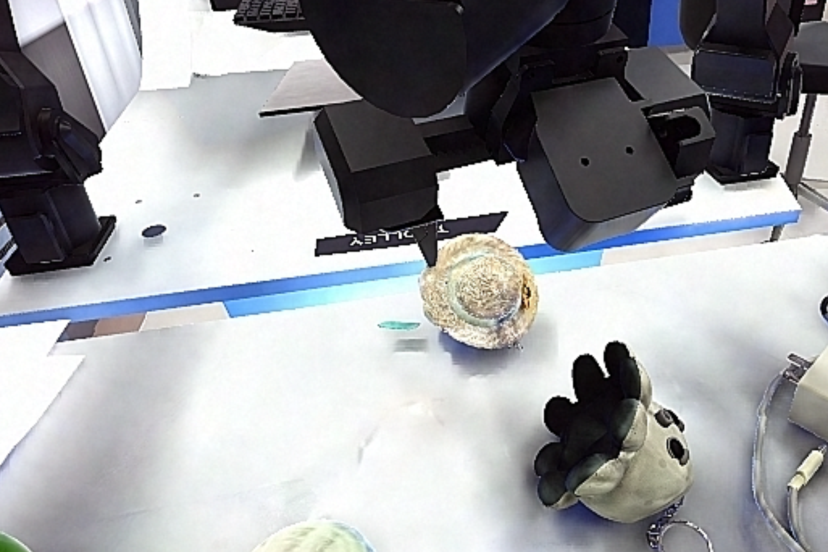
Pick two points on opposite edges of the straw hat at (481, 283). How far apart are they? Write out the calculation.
Real span: about 7.2 cm
Edges: (460, 340), (499, 239)
Span in the image = sqrt((499 - 460)^2 + (340 - 239)^2) = 108 px
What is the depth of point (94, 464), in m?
0.341
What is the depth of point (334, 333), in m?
0.428
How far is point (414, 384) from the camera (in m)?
0.384
